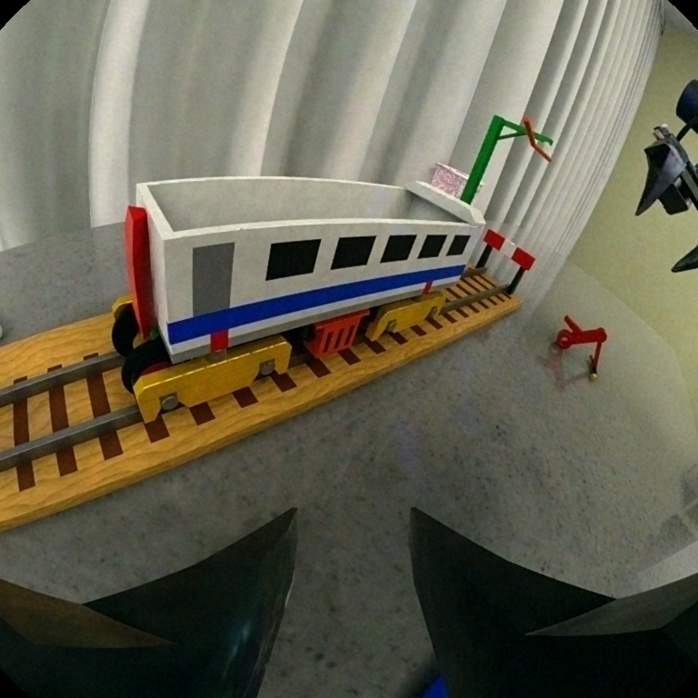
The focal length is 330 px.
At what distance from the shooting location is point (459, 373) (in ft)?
0.714

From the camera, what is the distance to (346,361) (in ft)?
0.599

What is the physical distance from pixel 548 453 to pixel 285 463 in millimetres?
167

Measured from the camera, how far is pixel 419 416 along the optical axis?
0.177 meters

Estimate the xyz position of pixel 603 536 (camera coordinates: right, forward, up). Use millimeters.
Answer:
(160, 136, -118)

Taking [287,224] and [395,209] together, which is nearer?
[287,224]

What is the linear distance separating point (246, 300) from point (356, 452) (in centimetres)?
8.8

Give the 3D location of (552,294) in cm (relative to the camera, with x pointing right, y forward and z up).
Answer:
(31.9, 43.9, 8.6)

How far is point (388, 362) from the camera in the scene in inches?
7.55

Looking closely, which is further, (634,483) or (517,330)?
(517,330)

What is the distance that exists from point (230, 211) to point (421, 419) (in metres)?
0.146

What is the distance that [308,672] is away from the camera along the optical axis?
7.1cm

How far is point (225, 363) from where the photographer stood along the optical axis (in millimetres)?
118

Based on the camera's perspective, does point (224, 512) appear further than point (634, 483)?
No

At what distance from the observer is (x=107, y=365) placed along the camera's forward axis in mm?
127

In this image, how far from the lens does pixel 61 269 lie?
7.12 inches

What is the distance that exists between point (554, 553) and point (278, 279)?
0.189m
